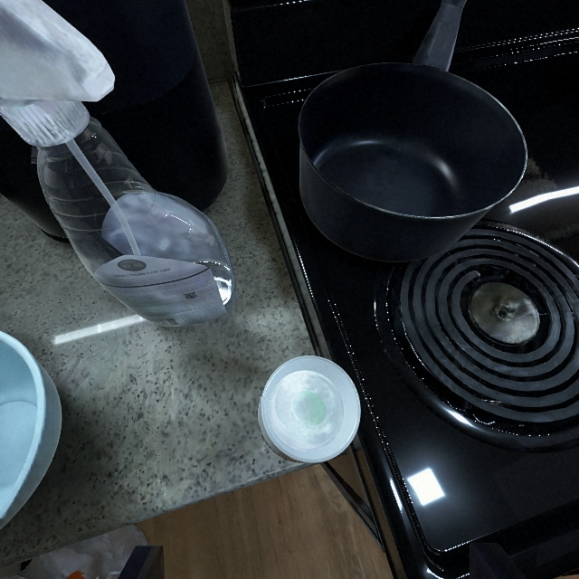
The black saucepan near [366, 140] sits 35.2 cm from the camera.
Between point [171, 319] and the clear spray bottle near [79, 183], the greater distance from the camera belongs to point [171, 319].
From the lens, point [313, 11] is about 35.5 cm away.
For point [127, 533] versus point [558, 363], closer to the camera is point [558, 363].
From the viewpoint of this photo, point [376, 90] is 30.6 cm away.
Measured from the camera, point [234, 202] is 40.2 cm away.
